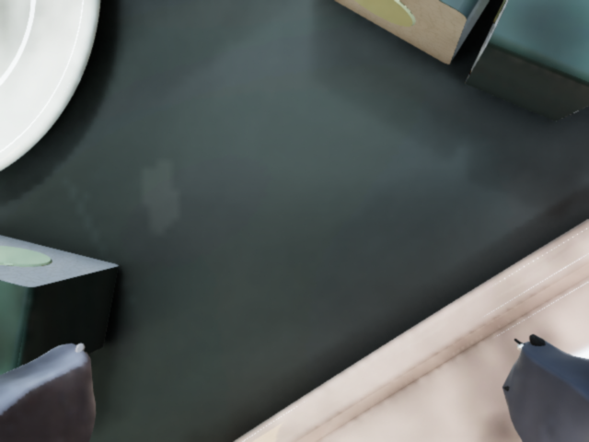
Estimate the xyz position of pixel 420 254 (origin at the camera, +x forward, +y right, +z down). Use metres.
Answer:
(0.133, 0.029, 0.008)

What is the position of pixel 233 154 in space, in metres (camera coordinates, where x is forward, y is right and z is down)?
(0.140, -0.015, -0.016)

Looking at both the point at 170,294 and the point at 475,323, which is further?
the point at 170,294

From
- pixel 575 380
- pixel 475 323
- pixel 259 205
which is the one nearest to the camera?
pixel 575 380

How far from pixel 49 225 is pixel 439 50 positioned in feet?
0.34

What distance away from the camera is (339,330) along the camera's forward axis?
13.7 cm

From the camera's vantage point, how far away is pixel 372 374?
12.4cm

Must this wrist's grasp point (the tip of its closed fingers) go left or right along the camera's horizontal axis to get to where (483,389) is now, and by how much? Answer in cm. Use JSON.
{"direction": "right", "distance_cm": 4.1}

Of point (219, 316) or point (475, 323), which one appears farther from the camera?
point (219, 316)

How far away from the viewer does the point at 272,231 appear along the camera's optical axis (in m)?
0.14

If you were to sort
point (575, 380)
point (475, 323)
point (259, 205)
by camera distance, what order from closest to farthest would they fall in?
point (575, 380)
point (475, 323)
point (259, 205)

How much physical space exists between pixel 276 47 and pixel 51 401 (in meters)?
0.09

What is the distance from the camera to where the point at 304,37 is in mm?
136

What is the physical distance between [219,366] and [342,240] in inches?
1.71

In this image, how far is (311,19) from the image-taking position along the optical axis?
5.33 inches

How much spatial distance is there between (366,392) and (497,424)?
3.2cm

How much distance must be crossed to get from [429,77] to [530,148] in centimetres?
2.7

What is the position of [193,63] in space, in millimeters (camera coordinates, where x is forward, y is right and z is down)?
(141, -24, -38)

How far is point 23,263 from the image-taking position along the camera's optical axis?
0.412ft

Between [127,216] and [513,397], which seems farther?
[127,216]

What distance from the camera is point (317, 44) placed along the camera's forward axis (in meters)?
0.14

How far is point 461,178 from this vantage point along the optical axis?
0.13 metres

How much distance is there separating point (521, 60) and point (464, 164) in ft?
0.12

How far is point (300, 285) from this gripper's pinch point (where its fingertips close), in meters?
0.06

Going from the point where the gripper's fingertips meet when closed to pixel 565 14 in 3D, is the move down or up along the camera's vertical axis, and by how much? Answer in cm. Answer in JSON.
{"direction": "up", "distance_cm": 5.8}

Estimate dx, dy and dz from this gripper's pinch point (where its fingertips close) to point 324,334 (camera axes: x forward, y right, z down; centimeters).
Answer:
(5.5, 0.6, 0.1)

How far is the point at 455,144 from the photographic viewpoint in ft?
0.43
